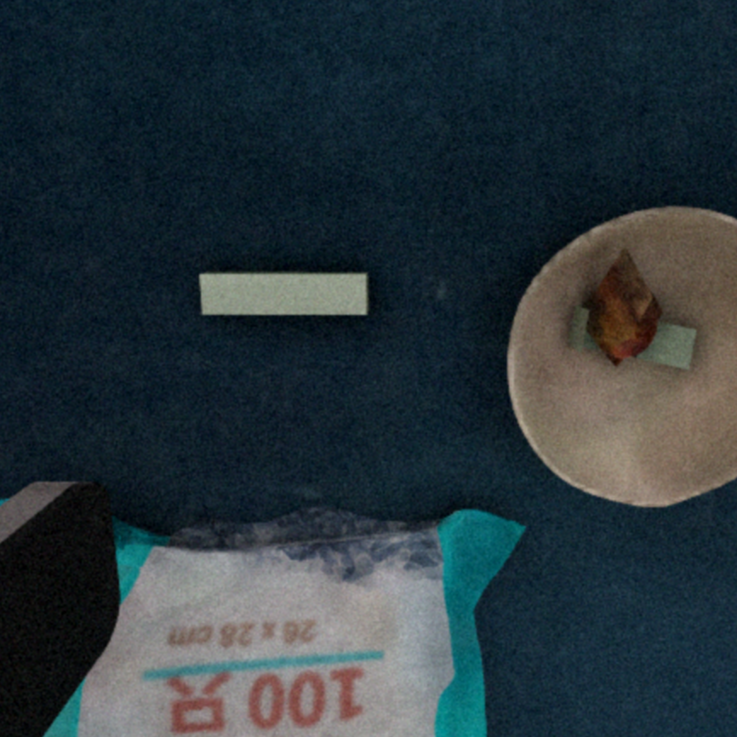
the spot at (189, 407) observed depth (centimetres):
30.9
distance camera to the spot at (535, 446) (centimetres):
23.1
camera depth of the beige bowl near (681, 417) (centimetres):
25.5
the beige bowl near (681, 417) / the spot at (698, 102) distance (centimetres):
14.0
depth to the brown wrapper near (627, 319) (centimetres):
24.3
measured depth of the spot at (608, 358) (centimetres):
26.9
